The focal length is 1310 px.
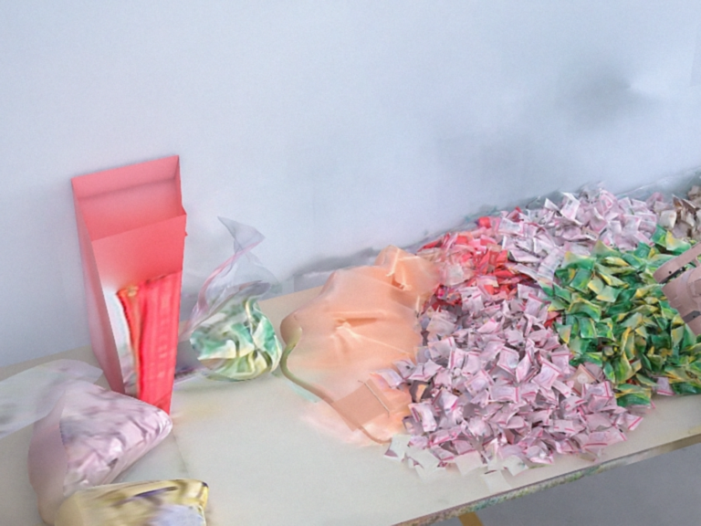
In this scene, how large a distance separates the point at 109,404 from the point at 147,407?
7.1cm

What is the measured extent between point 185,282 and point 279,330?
8.98 inches

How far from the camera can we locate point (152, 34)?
8.178 feet

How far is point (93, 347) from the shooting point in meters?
2.783

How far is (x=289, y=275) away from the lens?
2932 millimetres

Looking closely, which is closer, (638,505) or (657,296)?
(657,296)

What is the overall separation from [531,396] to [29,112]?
110.7 cm

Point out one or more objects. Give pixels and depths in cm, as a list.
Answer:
- pinkish-red container [121, 245]: 242.8 cm

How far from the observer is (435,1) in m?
2.687

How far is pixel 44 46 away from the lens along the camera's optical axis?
95.45 inches

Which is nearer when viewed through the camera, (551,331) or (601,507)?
(551,331)

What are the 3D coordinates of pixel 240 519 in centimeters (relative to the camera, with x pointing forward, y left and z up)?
(239.9, 20.1, -46.9)

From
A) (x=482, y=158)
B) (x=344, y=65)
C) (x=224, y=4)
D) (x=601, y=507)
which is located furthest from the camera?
(x=601, y=507)

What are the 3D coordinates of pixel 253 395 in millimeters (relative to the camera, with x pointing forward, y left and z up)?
(2675, 199, -271)

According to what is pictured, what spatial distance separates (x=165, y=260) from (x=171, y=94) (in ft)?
1.118

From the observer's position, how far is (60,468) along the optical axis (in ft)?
7.809

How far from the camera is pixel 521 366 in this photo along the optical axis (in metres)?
2.569

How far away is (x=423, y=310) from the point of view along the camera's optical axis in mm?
2888
